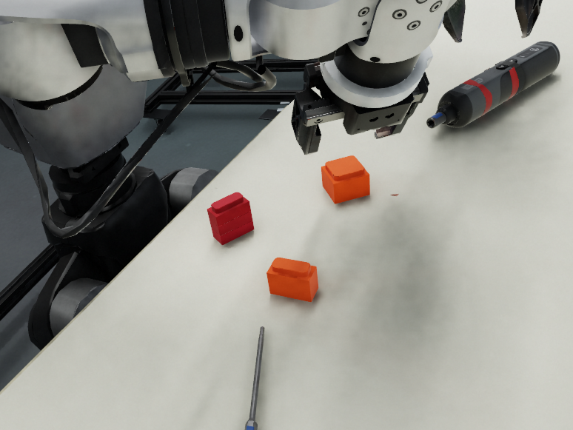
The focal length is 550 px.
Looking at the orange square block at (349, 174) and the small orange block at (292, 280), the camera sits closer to the small orange block.
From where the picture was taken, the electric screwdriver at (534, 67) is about 23.1 inches away.
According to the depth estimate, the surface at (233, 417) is 12.4 inches from the camera.
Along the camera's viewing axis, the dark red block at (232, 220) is 17.3 inches out.
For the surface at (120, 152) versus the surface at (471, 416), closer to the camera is the surface at (471, 416).
